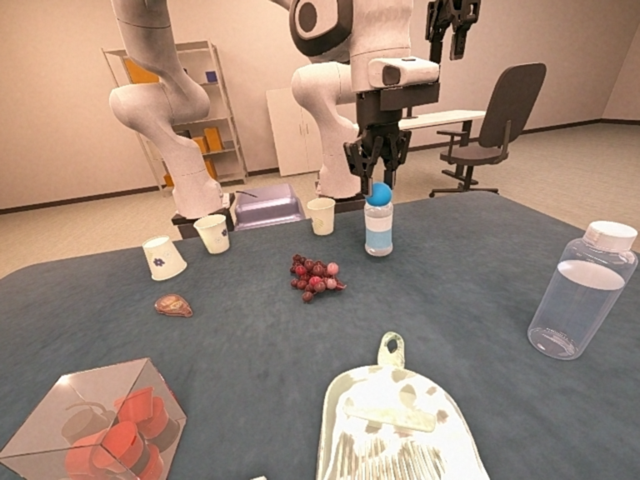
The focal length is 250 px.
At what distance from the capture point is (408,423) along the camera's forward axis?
0.858 feet

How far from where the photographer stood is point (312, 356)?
1.214ft

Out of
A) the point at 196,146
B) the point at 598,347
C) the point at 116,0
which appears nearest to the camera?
the point at 598,347

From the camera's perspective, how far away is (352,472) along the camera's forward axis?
0.242m

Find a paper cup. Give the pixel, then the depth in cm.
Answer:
(324,226), 66.6 cm

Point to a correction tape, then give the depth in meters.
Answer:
(161,305), 0.481 meters

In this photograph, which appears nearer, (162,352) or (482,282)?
(162,352)

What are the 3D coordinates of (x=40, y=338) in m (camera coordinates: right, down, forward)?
(-0.505, 0.178, 0.459)

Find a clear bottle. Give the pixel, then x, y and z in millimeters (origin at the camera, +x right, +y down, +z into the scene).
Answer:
(566, 327), at (293, 103, 302)

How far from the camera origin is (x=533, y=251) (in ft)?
1.733

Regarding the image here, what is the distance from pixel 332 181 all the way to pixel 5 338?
2.699 ft

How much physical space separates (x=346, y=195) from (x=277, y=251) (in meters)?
0.345

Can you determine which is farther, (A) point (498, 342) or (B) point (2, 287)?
(B) point (2, 287)

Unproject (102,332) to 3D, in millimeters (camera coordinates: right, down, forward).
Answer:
(-390, 166, 456)

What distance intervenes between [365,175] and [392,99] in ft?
0.440

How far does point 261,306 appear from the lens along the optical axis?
47.2cm

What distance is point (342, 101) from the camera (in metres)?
0.756

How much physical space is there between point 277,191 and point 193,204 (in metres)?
0.294

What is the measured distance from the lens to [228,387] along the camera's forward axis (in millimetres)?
343

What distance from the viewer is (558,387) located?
0.985 feet
